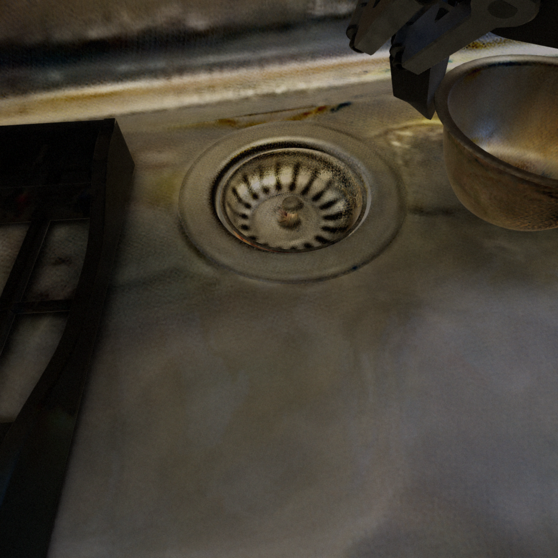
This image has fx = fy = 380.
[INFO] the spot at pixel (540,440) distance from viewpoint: 12.9 centimetres.
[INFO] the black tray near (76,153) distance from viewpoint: 19.5 centimetres.
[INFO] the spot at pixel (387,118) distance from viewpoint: 23.3 centimetres.
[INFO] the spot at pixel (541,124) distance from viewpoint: 16.5 centimetres.
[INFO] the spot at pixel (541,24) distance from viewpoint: 7.4 centimetres.
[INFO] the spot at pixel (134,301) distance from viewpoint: 16.6 centimetres.
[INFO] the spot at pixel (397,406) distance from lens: 13.7 centimetres.
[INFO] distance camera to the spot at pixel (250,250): 18.0 centimetres.
